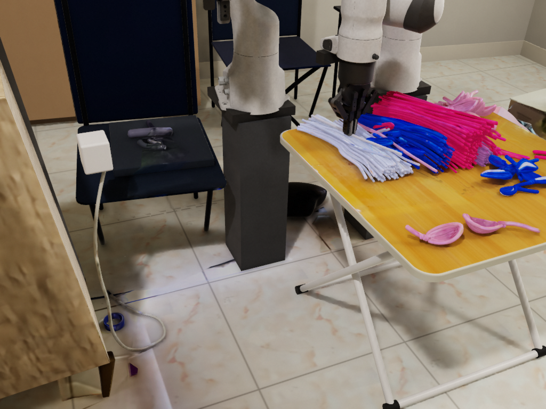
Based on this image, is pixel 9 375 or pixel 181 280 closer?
pixel 9 375

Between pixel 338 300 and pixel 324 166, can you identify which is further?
pixel 338 300

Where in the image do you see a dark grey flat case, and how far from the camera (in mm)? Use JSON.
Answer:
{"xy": [150, 146], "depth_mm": 1482}

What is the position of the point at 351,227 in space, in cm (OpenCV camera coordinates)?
(25.7, 7.6, 178.4)

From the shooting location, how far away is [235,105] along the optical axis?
4.411ft

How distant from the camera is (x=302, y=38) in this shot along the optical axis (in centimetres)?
296.1

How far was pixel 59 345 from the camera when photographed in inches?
42.41

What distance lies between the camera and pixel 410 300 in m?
1.497

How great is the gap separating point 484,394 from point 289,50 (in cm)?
160.1

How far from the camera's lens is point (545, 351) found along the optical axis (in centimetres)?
132.7

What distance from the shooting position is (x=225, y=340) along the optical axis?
1359 mm

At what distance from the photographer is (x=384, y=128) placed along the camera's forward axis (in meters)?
1.241

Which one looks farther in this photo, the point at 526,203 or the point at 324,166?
the point at 324,166

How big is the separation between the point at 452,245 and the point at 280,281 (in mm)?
696

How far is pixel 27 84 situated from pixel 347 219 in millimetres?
1435

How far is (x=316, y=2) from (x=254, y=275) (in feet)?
6.061

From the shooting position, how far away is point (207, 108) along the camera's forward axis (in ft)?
8.466

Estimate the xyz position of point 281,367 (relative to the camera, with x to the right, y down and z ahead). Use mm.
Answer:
(20, 388, 1293)

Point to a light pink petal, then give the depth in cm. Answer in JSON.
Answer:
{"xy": [483, 224], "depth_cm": 97.2}
